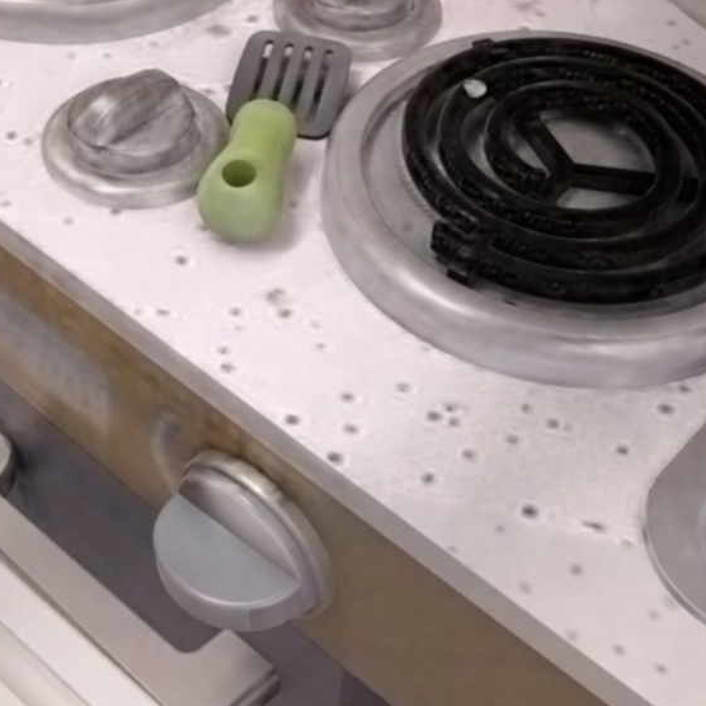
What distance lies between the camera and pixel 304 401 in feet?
0.980

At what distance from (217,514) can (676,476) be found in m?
0.121

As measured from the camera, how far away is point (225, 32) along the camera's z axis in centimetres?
39.7

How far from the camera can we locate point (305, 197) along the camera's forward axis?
348mm

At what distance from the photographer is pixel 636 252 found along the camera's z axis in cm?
31.5

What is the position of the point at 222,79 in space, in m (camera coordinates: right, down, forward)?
(-0.040, -0.083, 0.381)

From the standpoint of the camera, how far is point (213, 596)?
1.048ft

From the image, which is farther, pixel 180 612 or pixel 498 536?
pixel 180 612

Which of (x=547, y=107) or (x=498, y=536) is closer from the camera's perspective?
(x=498, y=536)

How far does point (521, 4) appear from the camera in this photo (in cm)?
41.7

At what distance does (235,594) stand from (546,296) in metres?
0.110

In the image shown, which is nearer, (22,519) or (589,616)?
(589,616)

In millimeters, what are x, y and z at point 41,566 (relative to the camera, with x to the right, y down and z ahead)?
(-106, 73, 413)

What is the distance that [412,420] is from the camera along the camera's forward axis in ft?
0.975

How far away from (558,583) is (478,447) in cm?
3.9

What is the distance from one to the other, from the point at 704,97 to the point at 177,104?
14.9 cm

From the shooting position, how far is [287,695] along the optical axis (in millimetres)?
400
